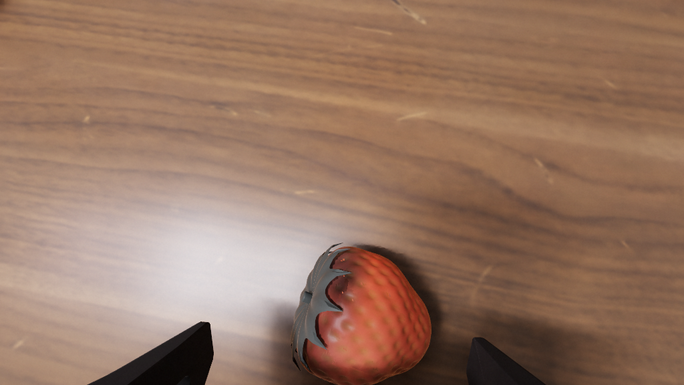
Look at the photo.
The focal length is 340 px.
deeper of the toy strawberry at (359, 319) and pixel (220, 285) - pixel (220, 285)
deeper of pixel (126, 331) and pixel (337, 319) - pixel (126, 331)
pixel (682, 375) camera distance - 0.132 meters
